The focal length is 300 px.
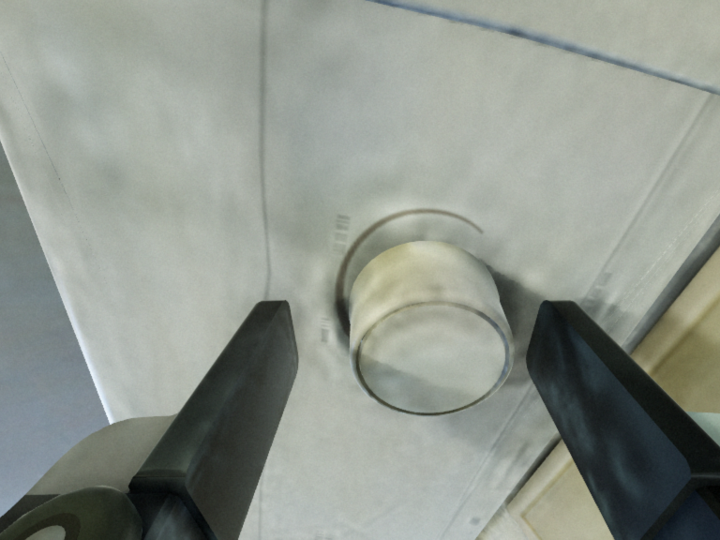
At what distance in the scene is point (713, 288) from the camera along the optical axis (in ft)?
0.313

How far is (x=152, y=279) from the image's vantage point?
8.4 cm

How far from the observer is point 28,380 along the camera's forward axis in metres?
0.367

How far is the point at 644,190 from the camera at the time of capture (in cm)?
5.9

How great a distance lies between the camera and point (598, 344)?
46 millimetres

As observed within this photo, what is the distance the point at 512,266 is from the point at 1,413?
21.01 inches

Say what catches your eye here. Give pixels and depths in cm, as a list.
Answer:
- dryer control knob (457, 337): 5.7 cm

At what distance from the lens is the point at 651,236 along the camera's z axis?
0.063m

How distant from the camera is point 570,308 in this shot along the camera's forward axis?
2.20 inches

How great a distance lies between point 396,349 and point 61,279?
91 millimetres

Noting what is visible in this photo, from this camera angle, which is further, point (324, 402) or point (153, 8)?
point (324, 402)

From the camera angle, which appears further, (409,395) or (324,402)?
(324,402)

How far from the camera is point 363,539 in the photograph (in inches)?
5.85

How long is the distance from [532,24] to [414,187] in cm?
3.4

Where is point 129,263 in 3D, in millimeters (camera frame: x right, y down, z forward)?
(-57, -1, 83)

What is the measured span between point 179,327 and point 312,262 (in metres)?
0.046

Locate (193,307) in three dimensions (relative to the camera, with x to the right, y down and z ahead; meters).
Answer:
(-0.044, 0.010, 0.087)
